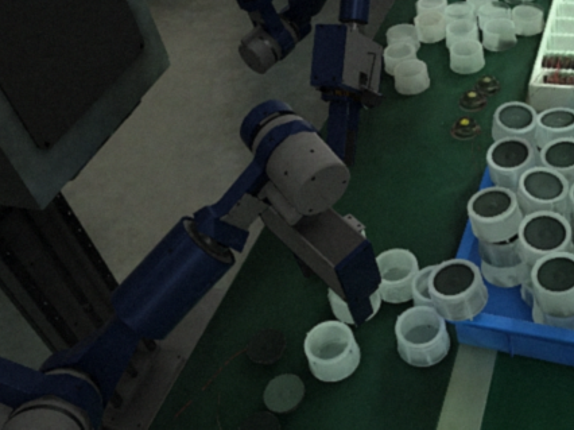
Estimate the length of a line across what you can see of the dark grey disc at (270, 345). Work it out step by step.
Physical span ≈ 5.3 cm
Opposite edges: (246, 345), (285, 345)
Span in pixels = 285 - 246 = 39 px
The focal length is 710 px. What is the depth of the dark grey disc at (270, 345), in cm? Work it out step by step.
Distance = focal length · physical span / span in pixels = 710 · 5.3 / 39 = 96.5 cm
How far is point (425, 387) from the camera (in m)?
0.868
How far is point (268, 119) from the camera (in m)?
0.598
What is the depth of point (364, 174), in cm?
117.9
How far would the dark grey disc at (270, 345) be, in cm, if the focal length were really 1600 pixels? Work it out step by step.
Distance = focal length · physical span / span in pixels = 1600 · 5.3 / 39 = 217.4 cm
